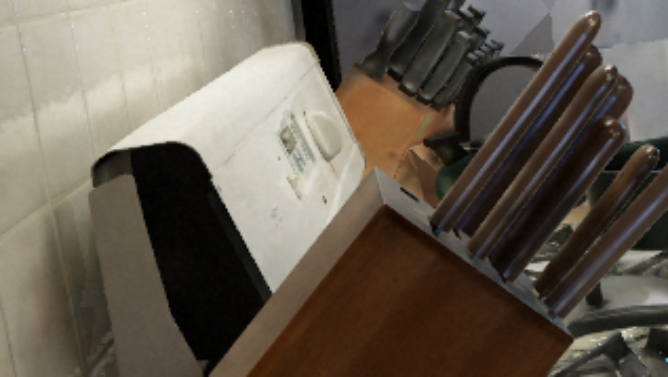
The estimated depth of point (60, 289) from the camera is 30 inches.
The distance between the lens and point (319, 171) is 45 inches.
In camera coordinates, point (603, 5) has a depth of 85 inches.
From the lens, point (7, 118) is about 28 inches away.
Of point (125, 76) and point (121, 186), the one sitting further away is point (125, 76).
